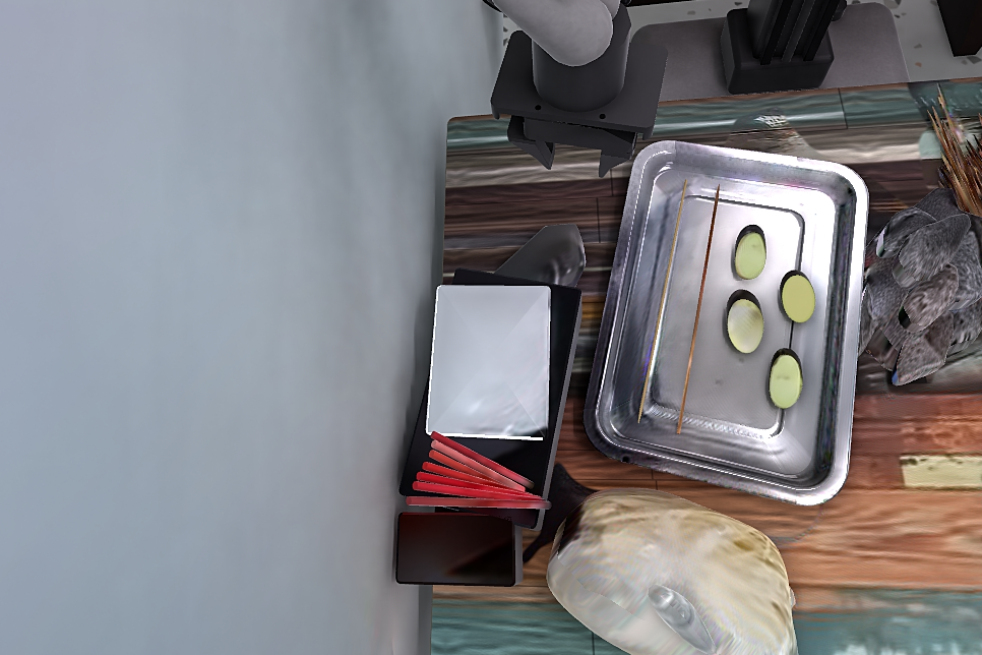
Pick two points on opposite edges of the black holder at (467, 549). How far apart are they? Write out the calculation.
True size ≈ 10.1 cm
Opposite edges: (396, 544), (522, 547)
Size in pixels = √((522 − 396)² + (547 − 544)²) = 126 px
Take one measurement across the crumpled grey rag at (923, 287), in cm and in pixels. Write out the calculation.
True size ≈ 15.0 cm
Opposite edges: (874, 358), (975, 215)
Size in pixels = √((975 − 874)² + (358 − 215)²) = 175 px
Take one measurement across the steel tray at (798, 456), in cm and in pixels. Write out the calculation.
True size ≈ 30.7 cm
Opposite edges: (710, 482), (754, 151)
Size in pixels = √((754 − 710)² + (482 − 151)²) = 334 px
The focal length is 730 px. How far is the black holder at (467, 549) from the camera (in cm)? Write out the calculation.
Depth = focal length × true size ÷ size in pixels = 730 × 10.1 ÷ 126 = 58.5 cm
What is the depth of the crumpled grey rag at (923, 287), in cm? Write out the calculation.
Depth = focal length × true size ÷ size in pixels = 730 × 15.0 ÷ 175 = 62.6 cm
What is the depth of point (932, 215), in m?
0.629
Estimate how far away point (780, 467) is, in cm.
59.7
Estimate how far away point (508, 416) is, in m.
0.587
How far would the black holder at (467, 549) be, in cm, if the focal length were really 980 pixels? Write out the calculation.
Depth = focal length × true size ÷ size in pixels = 980 × 10.1 ÷ 126 = 78.6 cm
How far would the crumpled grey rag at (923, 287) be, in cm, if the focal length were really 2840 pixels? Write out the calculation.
Depth = focal length × true size ÷ size in pixels = 2840 × 15.0 ÷ 175 = 243.4 cm
